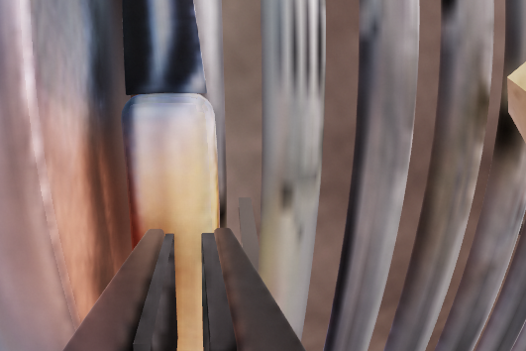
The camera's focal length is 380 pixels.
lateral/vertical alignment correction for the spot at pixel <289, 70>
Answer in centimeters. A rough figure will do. 3 centimetres right and 6 centimetres up to line up with the spot at pixel <289, 70>.
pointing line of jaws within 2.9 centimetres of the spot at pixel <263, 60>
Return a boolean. False
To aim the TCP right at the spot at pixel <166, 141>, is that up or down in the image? Direction: up.
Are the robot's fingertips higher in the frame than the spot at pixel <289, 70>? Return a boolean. False.
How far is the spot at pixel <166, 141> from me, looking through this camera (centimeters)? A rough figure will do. About 9 centimetres from the camera.
